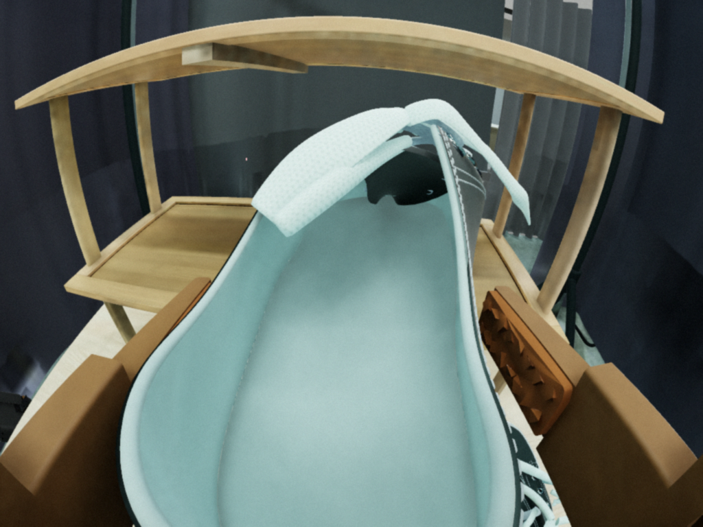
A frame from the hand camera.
From the camera, how far is the spot at column 603, row 94 (cm)? Format: JSON Answer: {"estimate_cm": 10.4}
From the camera, how far is the spot at column 201, row 248 (cm)? Format: JSON Answer: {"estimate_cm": 28.1}
From the camera, how far is the spot at column 670, row 355 (cm)? Format: JSON Answer: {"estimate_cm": 80.3}
From the camera, how far is the spot at column 565, row 66 (cm)? Format: JSON Answer: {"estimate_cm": 9.8}
